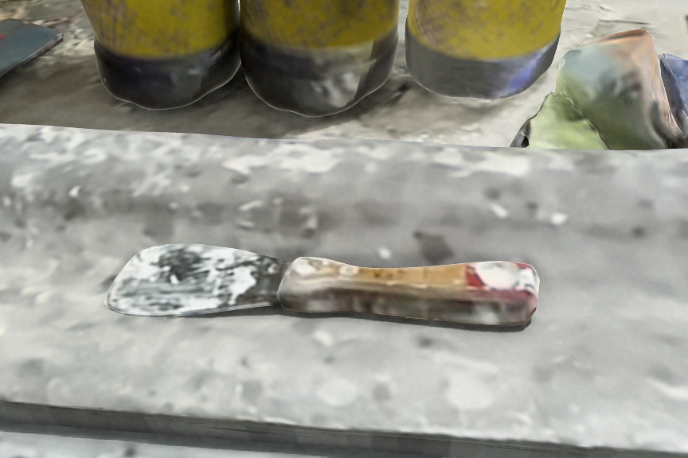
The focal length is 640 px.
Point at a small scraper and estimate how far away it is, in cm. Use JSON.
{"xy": [482, 286], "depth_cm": 27.5}
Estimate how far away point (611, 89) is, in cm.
36.5
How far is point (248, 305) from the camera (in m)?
0.283
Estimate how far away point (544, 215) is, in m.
0.307
